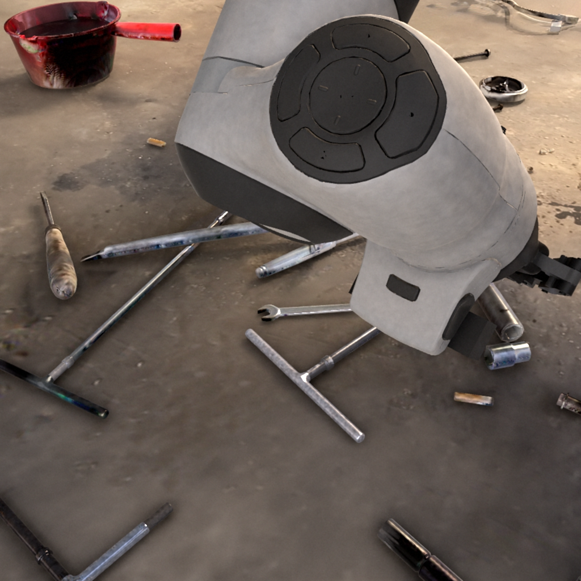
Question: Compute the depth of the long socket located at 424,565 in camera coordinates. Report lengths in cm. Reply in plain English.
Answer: It's about 43.7 cm away.

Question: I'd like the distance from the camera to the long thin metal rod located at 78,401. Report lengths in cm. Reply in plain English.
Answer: It's roughly 55.9 cm from the lens.

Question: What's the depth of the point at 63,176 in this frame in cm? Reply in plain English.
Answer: Its depth is about 86.3 cm.

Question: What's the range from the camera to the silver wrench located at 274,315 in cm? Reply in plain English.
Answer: The silver wrench located at 274,315 sits about 64.2 cm away.

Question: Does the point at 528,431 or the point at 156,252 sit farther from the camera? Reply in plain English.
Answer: The farther one is the point at 156,252.

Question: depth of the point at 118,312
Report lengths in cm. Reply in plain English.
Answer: Somewhere near 64.3 cm.

